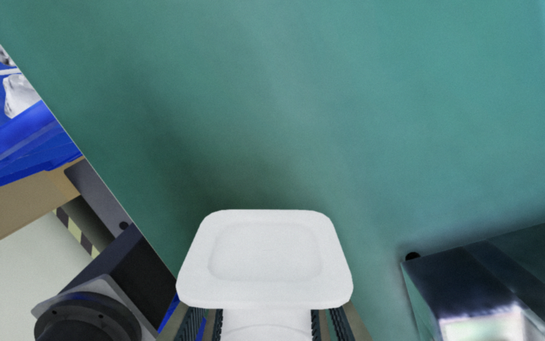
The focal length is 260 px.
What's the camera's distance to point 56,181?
About 71.8 cm

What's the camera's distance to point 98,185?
About 75.5 cm

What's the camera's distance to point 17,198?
About 61.4 cm

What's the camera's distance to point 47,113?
About 29.0 cm

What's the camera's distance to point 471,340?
About 19.8 cm

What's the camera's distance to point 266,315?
About 17.9 cm

